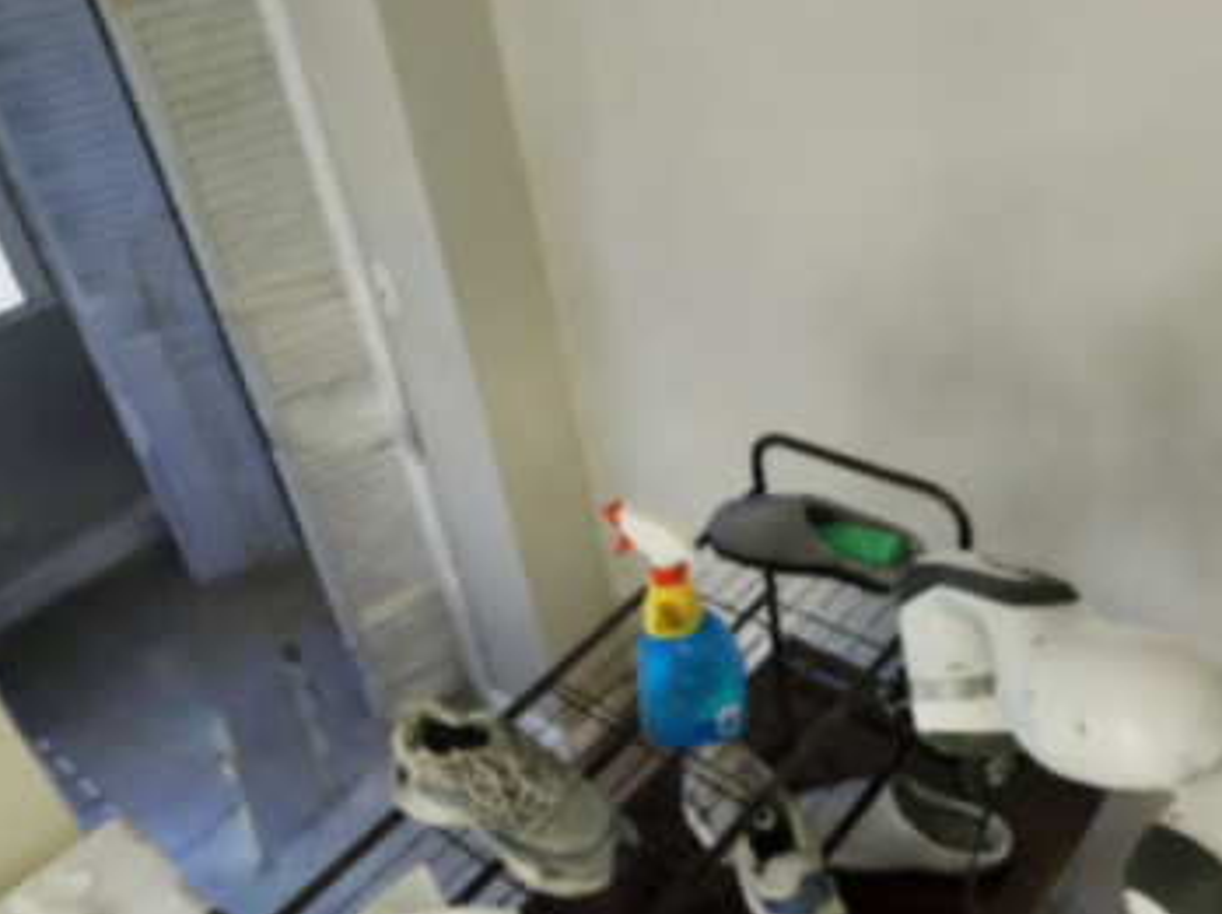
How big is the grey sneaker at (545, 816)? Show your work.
Physical span: about 25.2 cm
Edges: (395, 730), (630, 864)
Apparent span = sqrt((630 - 395)^2 + (864 - 730)^2) = 271 px
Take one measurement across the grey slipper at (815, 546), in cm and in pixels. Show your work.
Physical span: about 9.3 cm
Edges: (809, 577), (825, 497)
Apparent span = sqrt((825 - 809)^2 + (577 - 497)^2) = 82 px
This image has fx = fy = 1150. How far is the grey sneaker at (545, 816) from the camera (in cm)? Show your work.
Depth = focal length * physical span / apparent span = 1150 * 25.2 / 271 = 106.9 cm
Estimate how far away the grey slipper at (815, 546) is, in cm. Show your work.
Depth = focal length * physical span / apparent span = 1150 * 9.3 / 82 = 130.4 cm
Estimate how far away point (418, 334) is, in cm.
212.1
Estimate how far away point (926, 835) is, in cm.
135.4
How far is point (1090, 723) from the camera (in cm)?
71.9
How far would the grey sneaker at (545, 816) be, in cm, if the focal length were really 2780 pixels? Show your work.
Depth = focal length * physical span / apparent span = 2780 * 25.2 / 271 = 258.5 cm
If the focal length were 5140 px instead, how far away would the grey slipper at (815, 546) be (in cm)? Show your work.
Depth = focal length * physical span / apparent span = 5140 * 9.3 / 82 = 583.0 cm
